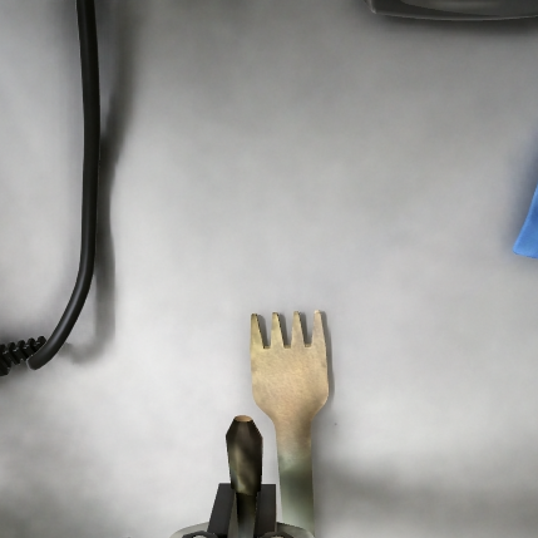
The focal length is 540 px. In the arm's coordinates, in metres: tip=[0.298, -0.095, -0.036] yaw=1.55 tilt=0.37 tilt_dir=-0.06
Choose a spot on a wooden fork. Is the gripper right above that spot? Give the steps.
Wooden fork: pixel (292, 406)
Going straight down, the gripper lands at: (253, 454)
Offset right in the picture: about 0.016 m
Offset up in the picture: about 0.027 m
Picture right, in the arm's axes = (cos(yaw), sin(yaw)) = (cos(1.55), sin(1.55)) = (0.021, 1.000)
Picture up, in the arm's axes = (-sin(yaw), cos(yaw)) = (-1.000, 0.021)
Move = offset right * picture right + offset up * picture up = 0.016 * (0.021, 1.000) + 0.027 * (-1.000, 0.021) = (-0.027, 0.017) m
Target = tip + move = (0.298, -0.095) + (-0.027, 0.017) = (0.271, -0.078) m
Distance to move = sqrt((-0.027)^2 + 0.017^2) = 0.032 m
Lined up (within 0.02 m)? 0.032 >= 0.02, so no
